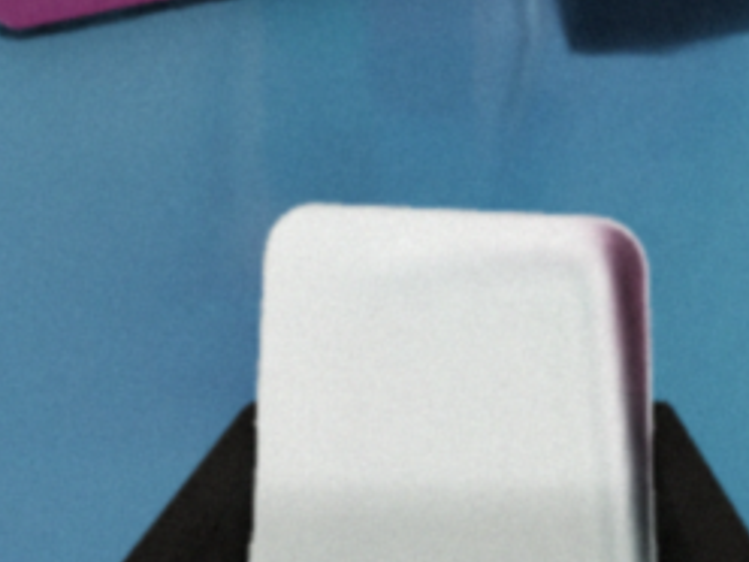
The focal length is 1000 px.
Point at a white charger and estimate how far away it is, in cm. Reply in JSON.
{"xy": [406, 560], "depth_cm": 10.5}
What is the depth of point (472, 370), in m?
0.11
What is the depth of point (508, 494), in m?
0.11
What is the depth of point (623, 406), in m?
0.11
